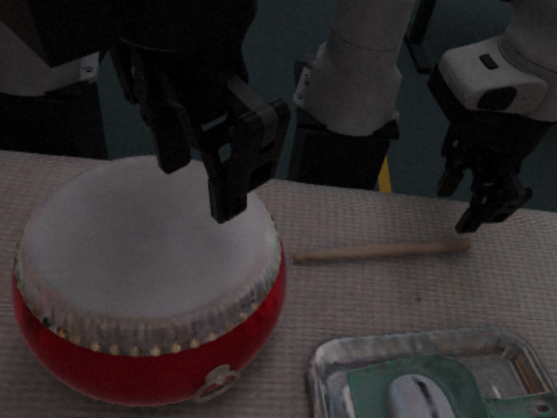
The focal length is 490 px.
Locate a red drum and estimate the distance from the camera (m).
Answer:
[180, 286], 0.382 m

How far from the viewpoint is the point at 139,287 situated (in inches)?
14.85

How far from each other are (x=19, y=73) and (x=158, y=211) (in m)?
0.438

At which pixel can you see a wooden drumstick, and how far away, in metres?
(422, 246), 0.610 metres

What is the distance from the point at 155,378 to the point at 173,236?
115mm

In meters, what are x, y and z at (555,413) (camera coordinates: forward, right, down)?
(0.452, 0.267, 0.198)

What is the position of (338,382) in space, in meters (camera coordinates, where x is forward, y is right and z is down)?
(0.479, 0.060, 0.173)

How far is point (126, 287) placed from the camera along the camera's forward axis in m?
0.376

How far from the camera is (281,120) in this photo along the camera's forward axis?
230mm

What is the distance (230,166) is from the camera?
253mm

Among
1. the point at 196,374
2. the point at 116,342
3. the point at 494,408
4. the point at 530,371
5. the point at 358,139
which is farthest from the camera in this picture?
the point at 358,139

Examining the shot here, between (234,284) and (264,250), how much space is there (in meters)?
0.045

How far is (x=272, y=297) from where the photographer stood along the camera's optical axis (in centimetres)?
42.0

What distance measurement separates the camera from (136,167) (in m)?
0.473

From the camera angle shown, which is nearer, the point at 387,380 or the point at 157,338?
the point at 157,338

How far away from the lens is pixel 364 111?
2.508ft

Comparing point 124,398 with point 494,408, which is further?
point 494,408

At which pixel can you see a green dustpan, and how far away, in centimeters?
(461, 394), 47.8 centimeters

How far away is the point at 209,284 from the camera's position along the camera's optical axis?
0.386 metres

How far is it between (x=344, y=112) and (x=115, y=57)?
1.684ft
